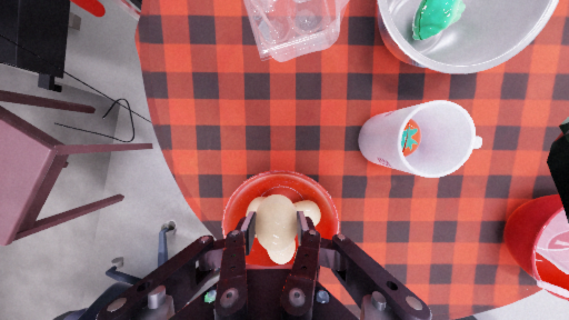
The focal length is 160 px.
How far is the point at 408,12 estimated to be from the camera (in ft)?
0.802

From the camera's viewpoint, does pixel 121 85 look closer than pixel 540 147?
No

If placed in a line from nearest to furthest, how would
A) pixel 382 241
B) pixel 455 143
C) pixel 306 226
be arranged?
pixel 306 226
pixel 455 143
pixel 382 241

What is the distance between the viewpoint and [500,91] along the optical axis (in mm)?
260

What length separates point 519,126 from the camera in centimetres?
26.6

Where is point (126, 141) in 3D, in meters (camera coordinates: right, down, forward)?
(-0.962, -0.111, 0.998)

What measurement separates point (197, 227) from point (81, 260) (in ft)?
2.717

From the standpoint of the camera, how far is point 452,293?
302 mm

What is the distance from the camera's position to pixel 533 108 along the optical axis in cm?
26.2

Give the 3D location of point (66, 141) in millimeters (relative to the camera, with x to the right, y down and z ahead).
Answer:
(-1340, -112, 1008)

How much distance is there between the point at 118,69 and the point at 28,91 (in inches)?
22.25

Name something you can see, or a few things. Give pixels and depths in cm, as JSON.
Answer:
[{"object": "green broccoli toy", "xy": [433, 11], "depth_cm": 21.0}, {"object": "egg", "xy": [282, 210], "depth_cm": 15.4}, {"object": "white mug", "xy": [445, 146], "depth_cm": 20.2}]

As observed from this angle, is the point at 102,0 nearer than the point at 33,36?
No

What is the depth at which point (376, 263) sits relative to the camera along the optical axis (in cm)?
9.1

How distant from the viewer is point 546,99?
0.261 meters

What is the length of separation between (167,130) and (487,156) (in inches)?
20.83

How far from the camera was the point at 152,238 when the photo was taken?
108.0 centimetres

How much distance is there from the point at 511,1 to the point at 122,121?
4.865 feet
